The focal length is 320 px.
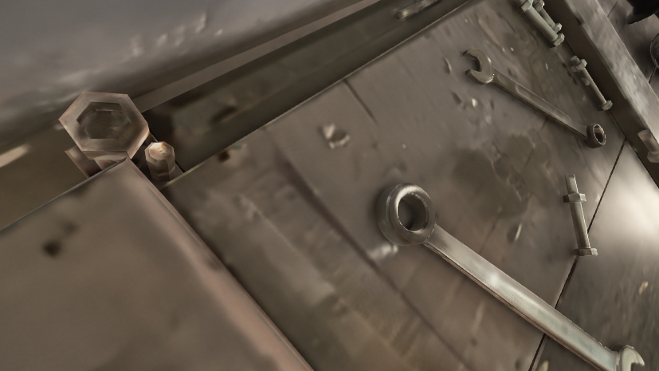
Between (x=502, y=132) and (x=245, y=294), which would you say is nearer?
(x=245, y=294)

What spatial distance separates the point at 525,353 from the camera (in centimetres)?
18.6

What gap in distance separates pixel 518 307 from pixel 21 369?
0.701 ft

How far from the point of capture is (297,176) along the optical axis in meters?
0.15

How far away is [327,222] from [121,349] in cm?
8.5

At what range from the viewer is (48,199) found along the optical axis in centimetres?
21.6

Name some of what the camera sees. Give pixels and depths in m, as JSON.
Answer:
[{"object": "small wrench", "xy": [597, 140], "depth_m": 0.258}, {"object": "large silver wrench", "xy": [555, 323], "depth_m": 0.193}, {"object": "silver bolt", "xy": [651, 144], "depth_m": 0.219}]

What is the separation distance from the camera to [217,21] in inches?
6.00

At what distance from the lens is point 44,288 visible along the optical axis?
9.3 centimetres

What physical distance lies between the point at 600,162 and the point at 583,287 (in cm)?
12.3

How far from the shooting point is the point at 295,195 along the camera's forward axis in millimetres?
148

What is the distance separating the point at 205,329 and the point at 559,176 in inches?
10.42

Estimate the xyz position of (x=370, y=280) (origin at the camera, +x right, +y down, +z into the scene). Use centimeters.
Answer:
(2.0, 4.5, 15.4)

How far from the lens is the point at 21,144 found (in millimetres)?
147

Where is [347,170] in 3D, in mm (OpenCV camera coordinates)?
(10, -8, 161)

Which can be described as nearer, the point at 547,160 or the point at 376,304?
the point at 376,304

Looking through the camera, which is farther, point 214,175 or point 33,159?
point 33,159

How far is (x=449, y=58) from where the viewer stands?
8.42 inches
